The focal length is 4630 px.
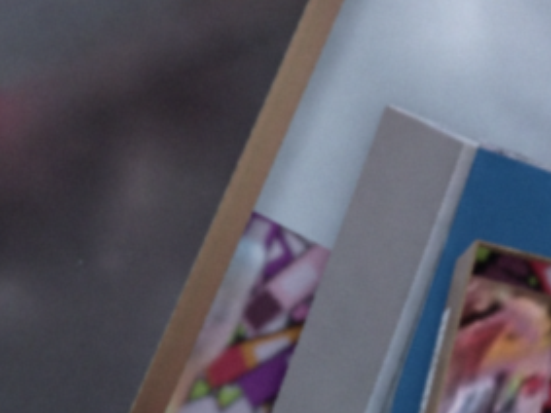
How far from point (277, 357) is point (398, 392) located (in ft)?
0.458

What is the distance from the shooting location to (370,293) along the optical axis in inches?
151.73

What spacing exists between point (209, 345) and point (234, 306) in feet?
0.129

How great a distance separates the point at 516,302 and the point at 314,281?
306mm

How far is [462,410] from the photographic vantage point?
11.956ft

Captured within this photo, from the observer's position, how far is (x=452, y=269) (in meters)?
3.814

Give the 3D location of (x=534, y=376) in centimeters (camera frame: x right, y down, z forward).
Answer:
(20.4, 13.5, 365.0)

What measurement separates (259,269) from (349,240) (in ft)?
0.271

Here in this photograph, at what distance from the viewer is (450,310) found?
12.217 ft

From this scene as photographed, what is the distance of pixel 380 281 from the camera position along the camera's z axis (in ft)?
12.638

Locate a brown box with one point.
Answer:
(487, 378)

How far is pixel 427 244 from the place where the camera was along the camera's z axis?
383.7 centimetres

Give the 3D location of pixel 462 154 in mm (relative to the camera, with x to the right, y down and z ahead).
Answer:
(156, -43, 3850)

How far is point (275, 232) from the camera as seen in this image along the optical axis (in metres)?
3.916

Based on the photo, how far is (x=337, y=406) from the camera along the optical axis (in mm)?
3833
